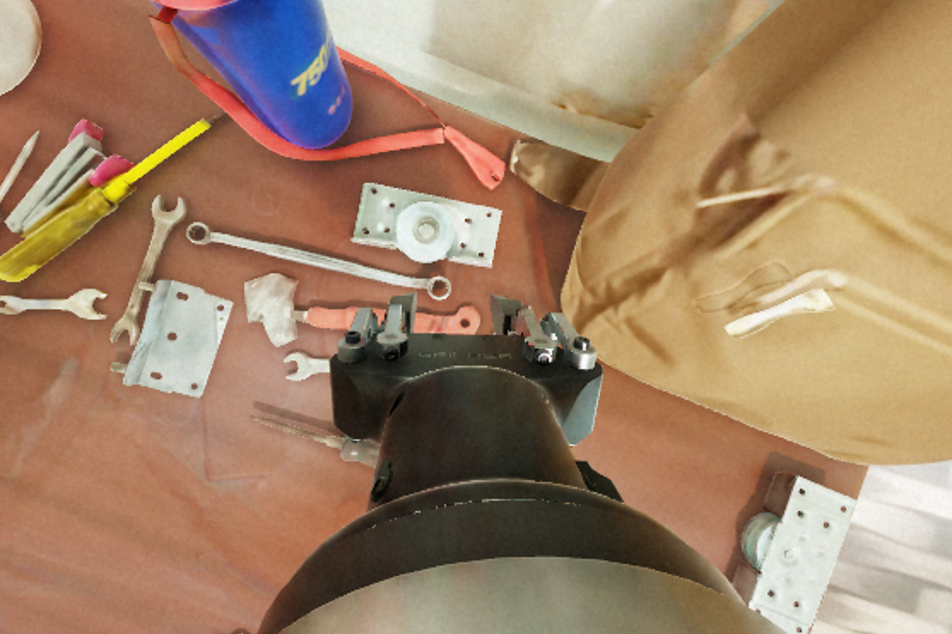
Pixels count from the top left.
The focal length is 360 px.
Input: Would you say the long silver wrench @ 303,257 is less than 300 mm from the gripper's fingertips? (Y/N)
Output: Y
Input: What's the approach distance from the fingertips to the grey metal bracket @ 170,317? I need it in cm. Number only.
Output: 4.1
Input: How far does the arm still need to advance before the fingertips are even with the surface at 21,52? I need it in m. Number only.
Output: 0.098
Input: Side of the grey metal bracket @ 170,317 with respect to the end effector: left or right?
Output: left
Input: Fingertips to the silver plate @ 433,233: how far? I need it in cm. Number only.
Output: 6.5
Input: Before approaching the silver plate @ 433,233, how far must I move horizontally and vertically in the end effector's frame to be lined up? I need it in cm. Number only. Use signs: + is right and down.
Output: -1.4, -3.5
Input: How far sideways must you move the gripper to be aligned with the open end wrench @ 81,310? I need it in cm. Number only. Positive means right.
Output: -29.1
